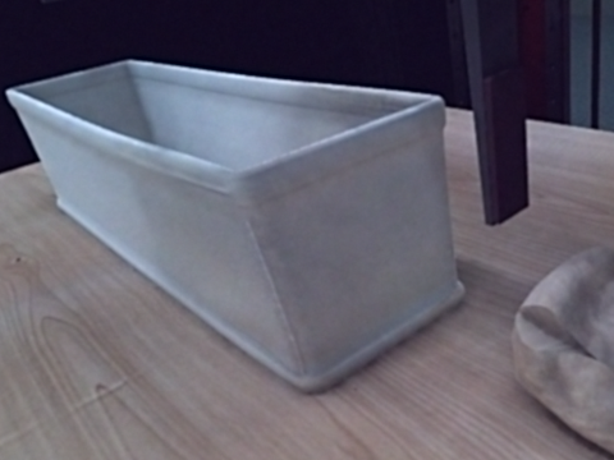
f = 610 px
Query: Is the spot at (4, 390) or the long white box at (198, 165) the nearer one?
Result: long white box at (198, 165)
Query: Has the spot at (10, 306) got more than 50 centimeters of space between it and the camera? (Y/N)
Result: N
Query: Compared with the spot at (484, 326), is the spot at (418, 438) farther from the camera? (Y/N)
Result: N
